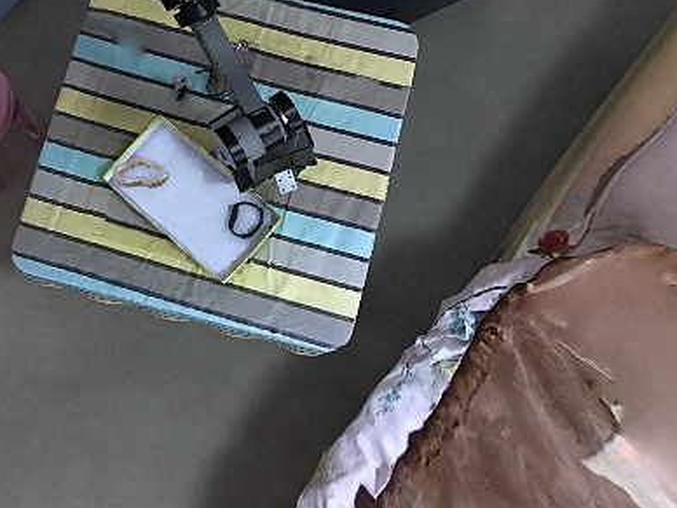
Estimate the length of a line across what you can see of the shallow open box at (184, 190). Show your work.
True size ≈ 28.9 cm
Edge pixels: (131, 145), (254, 251)
Size in pixels = √((254 − 131)² + (251 − 145)²) = 162 px
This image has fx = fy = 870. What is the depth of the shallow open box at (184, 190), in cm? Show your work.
Depth = focal length × true size ÷ size in pixels = 870 × 28.9 ÷ 162 = 155.2 cm
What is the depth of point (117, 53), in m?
1.583
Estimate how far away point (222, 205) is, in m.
1.515
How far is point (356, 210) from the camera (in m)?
1.500
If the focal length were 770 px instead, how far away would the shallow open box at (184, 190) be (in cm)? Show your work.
Depth = focal length × true size ÷ size in pixels = 770 × 28.9 ÷ 162 = 137.4 cm
